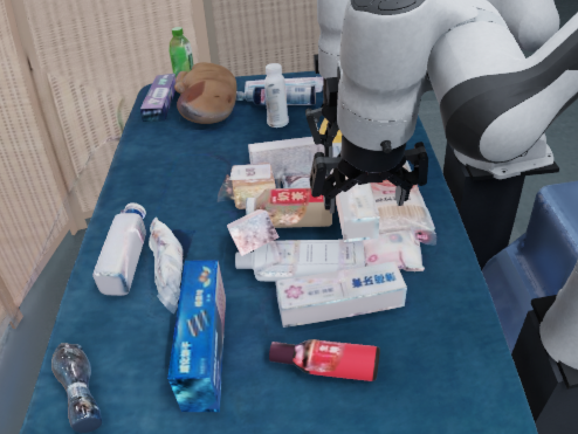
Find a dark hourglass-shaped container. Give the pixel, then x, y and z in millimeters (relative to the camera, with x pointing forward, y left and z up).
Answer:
(78, 374), at (733, 296, -231)

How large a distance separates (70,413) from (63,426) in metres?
0.047

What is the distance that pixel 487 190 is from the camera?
1124mm

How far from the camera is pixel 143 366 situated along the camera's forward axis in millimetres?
792

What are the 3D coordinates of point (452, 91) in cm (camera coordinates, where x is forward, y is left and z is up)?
(45.9, -14.3, 10.7)

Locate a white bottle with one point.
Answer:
[121, 252]

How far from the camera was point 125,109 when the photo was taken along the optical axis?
192.9 centimetres

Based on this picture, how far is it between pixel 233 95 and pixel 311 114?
43.4 centimetres

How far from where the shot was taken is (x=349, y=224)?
0.831 m

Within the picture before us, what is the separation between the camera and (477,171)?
1.092 m

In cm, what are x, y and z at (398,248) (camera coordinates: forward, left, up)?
(92.5, -18.4, -5.5)

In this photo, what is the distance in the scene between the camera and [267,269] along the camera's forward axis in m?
0.892

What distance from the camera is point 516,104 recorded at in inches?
16.75

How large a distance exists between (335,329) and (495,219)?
54.7 centimetres

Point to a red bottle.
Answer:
(318, 355)

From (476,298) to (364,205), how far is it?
240mm

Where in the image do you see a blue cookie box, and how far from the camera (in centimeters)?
(186, 377), 67.5 centimeters

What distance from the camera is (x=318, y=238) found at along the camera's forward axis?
988 millimetres

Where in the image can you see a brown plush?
(211, 87)
